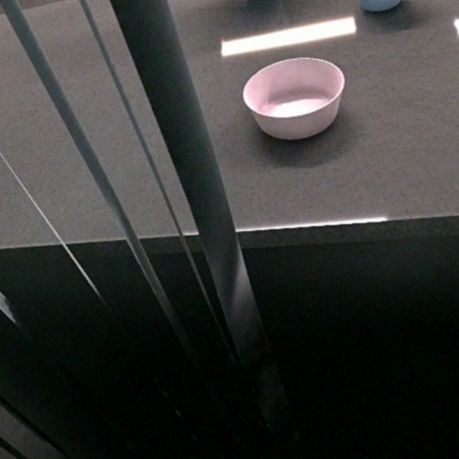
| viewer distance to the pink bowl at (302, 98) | 680 millimeters |
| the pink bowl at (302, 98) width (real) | 119 millimeters |
